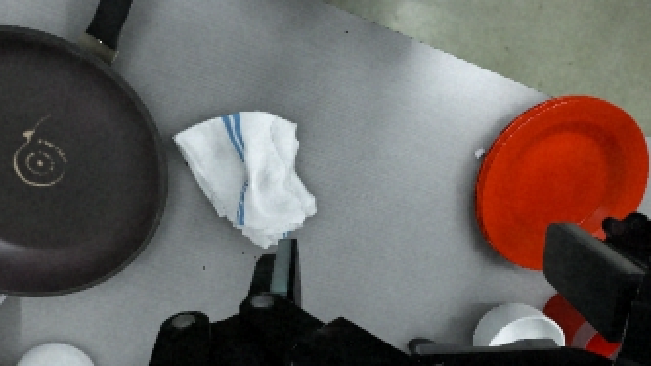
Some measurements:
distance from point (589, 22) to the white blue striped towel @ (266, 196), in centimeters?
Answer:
159.8
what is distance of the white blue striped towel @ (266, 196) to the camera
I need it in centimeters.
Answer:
52.0
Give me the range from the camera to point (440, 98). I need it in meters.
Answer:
0.613
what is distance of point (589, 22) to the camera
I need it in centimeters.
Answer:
162.4
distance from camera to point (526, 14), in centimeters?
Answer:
157.0
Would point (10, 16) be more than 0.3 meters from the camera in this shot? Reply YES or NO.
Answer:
YES
